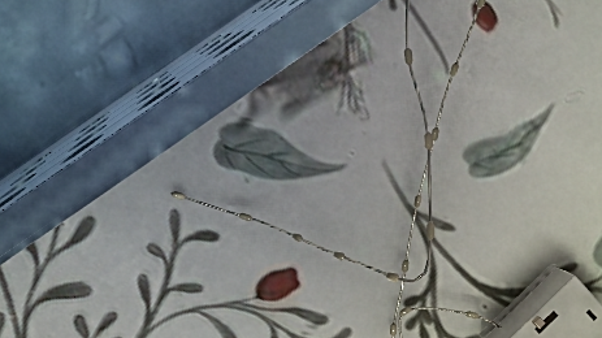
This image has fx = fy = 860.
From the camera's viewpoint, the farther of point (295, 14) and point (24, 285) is point (24, 285).
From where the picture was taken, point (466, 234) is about two hundred twenty-four millimetres away.
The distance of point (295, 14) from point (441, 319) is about one hundred twenty-two millimetres.
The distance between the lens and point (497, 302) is two hundred twenty-seven millimetres.
